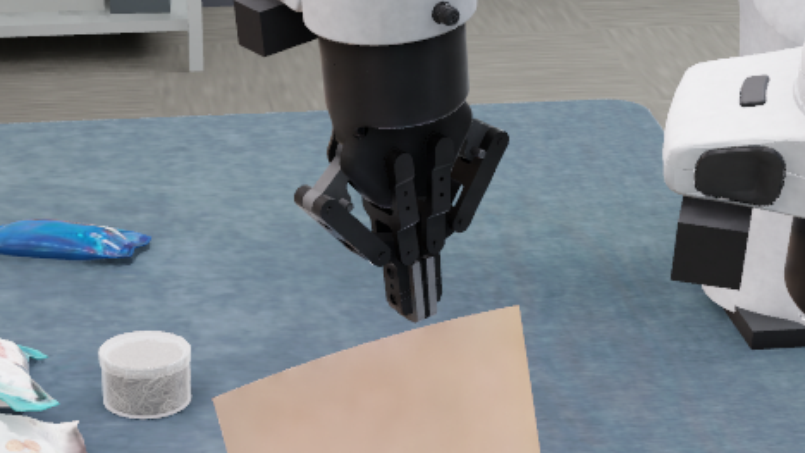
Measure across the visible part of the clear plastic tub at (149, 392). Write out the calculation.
Actual size: about 6.0 cm
Endpoints: (103, 394), (190, 391)
Size in pixels = sqrt((190 - 103)^2 + (394 - 391)^2) = 87 px
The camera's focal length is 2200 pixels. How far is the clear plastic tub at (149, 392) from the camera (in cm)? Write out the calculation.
Depth = focal length * actual size / size in pixels = 2200 * 6.0 / 87 = 151.7 cm
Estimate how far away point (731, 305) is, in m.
1.64
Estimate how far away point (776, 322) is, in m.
1.61
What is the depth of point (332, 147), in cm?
112.7
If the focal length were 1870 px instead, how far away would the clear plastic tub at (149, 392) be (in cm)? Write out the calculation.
Depth = focal length * actual size / size in pixels = 1870 * 6.0 / 87 = 129.0 cm
